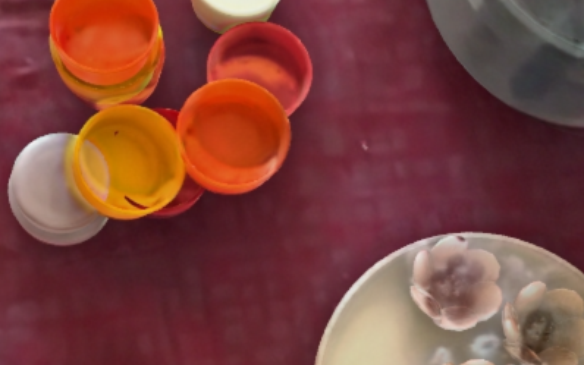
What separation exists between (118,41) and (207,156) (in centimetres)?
4.0

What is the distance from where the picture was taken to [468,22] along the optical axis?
0.325m

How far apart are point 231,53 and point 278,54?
0.014m

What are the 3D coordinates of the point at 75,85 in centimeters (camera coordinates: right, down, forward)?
(-5.8, -2.6, 29.3)

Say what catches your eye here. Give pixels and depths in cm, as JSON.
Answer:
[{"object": "yellow cap", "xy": [154, 163], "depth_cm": 30.7}, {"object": "orange cap", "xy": [226, 145], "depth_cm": 30.8}]

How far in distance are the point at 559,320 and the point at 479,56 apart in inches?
3.10

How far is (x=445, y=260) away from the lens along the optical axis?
1.031ft

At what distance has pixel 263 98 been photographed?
0.303 meters

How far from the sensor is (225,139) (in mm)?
308

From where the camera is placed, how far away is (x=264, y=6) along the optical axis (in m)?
0.315

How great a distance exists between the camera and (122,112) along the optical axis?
29.6 cm

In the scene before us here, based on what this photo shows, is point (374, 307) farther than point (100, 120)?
Yes

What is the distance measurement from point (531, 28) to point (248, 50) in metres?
0.082

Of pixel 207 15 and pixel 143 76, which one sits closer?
pixel 143 76

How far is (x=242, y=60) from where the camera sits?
1.083ft

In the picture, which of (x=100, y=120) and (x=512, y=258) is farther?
(x=512, y=258)

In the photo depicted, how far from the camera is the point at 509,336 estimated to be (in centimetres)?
30.8

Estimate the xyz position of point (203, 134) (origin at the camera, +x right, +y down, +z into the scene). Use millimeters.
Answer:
(-25, -13, 308)
